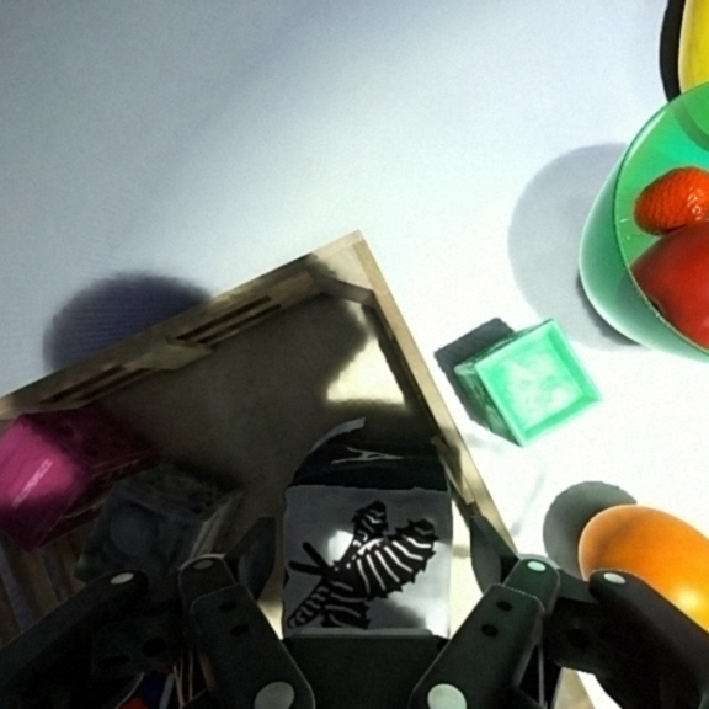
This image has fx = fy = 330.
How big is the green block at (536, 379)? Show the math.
True span ≈ 7.3 cm
Edges: (479, 413), (577, 356)
Span in the image = √((577 - 479)² + (413 - 356)²) = 113 px
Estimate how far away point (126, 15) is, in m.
0.26
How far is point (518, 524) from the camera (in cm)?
22.9
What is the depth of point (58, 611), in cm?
7.5
